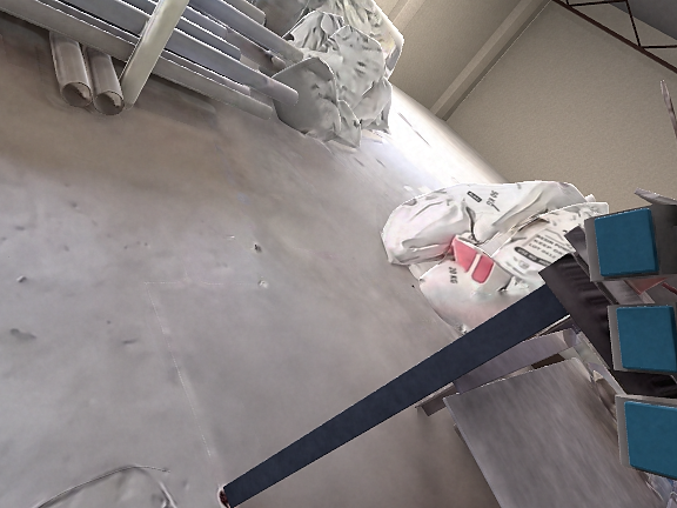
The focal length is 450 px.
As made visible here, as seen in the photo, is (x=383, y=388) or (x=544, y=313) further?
(x=383, y=388)

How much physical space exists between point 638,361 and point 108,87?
1988 millimetres

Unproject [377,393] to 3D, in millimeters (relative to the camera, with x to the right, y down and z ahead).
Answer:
(68, 241, 775)

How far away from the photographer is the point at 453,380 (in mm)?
693

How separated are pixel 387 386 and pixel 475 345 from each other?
175 millimetres

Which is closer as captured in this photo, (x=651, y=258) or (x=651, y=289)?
(x=651, y=258)

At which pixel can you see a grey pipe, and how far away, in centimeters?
(68,75), 162.1 centimeters

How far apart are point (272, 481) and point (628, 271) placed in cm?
91.4

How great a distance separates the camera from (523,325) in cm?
63.6

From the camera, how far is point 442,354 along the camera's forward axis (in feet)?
2.321

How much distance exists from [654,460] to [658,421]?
13 millimetres

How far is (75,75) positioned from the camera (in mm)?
1630

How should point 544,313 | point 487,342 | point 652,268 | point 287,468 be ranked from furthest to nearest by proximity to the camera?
point 287,468, point 487,342, point 544,313, point 652,268

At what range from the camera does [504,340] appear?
0.650 m

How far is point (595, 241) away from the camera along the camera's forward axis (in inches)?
6.83

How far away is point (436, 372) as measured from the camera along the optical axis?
0.711 m

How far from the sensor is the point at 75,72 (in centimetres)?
164.5

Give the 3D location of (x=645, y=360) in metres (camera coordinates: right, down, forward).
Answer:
(0.107, 0.037, 0.159)
